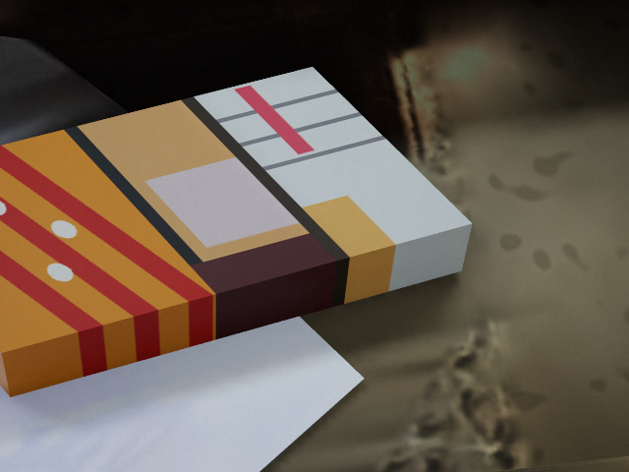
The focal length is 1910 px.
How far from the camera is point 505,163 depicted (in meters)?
0.502

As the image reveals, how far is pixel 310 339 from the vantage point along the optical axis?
1.544ft

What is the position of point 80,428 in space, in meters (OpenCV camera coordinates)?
(-0.056, 0.046, 0.456)

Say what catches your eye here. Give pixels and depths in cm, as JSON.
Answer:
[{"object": "cigarette pack", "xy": [158, 260], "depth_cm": 45.4}]

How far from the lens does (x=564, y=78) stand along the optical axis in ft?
1.697

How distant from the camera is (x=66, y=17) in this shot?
521 millimetres

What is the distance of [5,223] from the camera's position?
1.499ft

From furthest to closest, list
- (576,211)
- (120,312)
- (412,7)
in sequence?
1. (412,7)
2. (576,211)
3. (120,312)

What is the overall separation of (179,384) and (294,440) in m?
0.031

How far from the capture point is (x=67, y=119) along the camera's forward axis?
1.612 feet

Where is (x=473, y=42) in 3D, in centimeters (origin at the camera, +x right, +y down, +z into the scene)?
(4.3, -5.3, 52.2)

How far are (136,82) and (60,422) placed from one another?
4.02 inches

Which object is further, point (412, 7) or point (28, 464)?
point (412, 7)

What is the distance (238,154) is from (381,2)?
82 mm

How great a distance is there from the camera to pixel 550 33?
525 millimetres

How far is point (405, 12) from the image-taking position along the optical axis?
52.7cm

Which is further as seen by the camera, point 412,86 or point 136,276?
point 412,86

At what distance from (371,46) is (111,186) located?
9.4 centimetres
